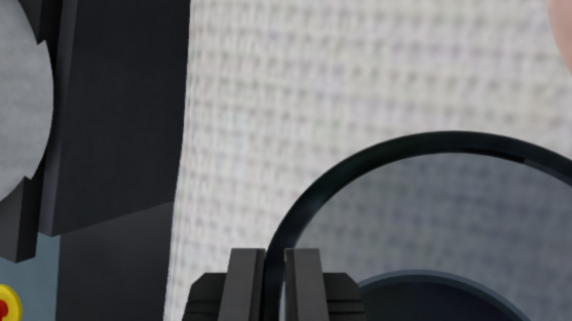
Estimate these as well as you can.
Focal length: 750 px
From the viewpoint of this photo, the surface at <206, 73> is 35 cm away.
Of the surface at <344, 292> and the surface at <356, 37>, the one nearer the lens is the surface at <344, 292>.
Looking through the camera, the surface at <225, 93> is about 34 cm away.
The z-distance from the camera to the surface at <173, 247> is 38 cm.
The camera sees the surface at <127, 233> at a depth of 111 cm.
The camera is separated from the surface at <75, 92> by 40 cm.
